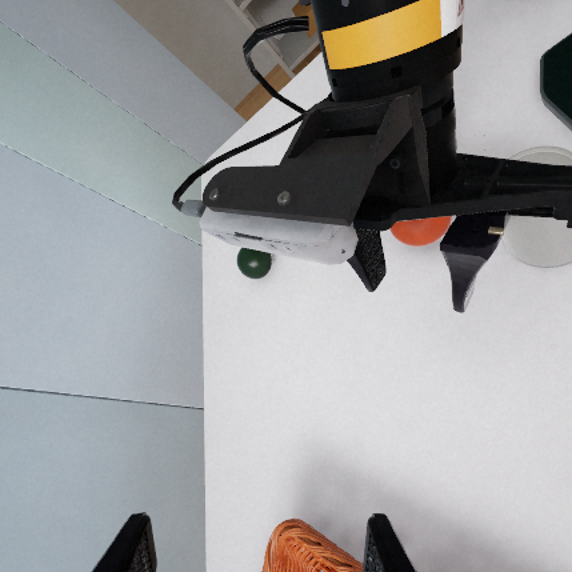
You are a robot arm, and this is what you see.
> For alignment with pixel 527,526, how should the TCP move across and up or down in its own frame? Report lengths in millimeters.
It's 190 mm to the right and 157 mm down in the gripper's frame.
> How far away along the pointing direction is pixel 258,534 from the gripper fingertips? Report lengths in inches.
Around 8.8 in forward.
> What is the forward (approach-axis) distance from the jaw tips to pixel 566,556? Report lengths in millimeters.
I'd say 102 mm.
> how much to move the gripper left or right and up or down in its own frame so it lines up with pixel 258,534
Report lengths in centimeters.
Aligning the claw with pixel 258,534 in the gripper's own frame takes 1.8 cm to the left and 30.7 cm down.
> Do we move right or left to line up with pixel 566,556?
Pixel 566,556? right.
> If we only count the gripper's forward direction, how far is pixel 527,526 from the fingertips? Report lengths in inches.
4.8 in forward.
